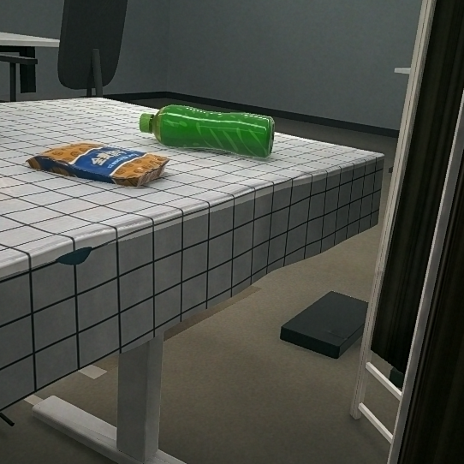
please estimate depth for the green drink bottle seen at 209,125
Approximately 36.8 in.
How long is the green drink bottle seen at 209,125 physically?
7.7 in.
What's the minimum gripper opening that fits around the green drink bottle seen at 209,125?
About 2.2 in.
